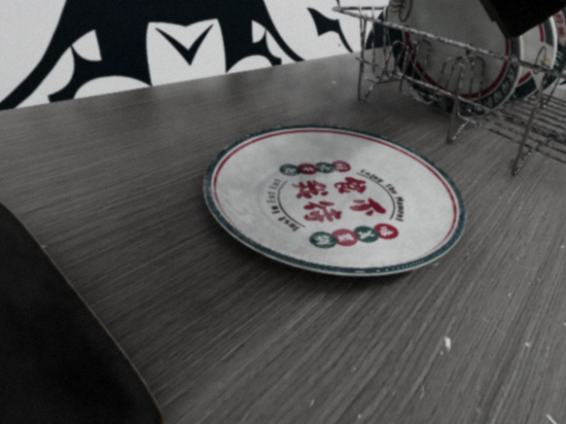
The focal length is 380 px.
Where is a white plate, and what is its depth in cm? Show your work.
Pixel: (305, 199)
Edge pixels: (205, 174), (464, 226)
Apparent span = √((464 - 205)² + (226 - 174)²) = 264 px
Actual span ≈ 19.4 cm
Distance = focal length · actual span / apparent span = 380 · 19.4 / 264 = 27.9 cm
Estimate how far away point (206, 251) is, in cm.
24.7
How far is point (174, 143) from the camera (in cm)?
36.3
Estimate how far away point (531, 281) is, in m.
0.261
